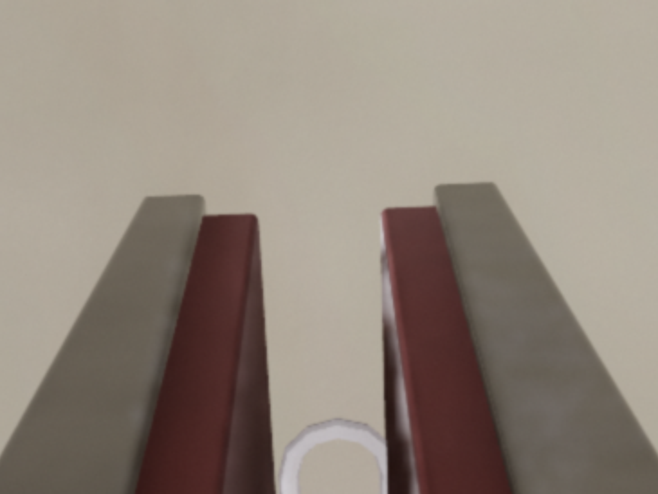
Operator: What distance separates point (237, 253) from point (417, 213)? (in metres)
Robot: Taking depth into account, point (237, 253) and point (417, 213) are 0.01 m apart.
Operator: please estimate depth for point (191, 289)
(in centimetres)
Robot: The depth of point (191, 289) is 6 cm.
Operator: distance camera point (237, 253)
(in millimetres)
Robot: The range from the camera to point (237, 253) is 65 mm.
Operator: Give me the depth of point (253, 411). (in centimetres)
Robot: Seen from the camera, point (253, 411) lies at a depth of 6 cm.
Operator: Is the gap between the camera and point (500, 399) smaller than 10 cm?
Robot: yes
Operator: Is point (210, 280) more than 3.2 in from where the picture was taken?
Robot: no
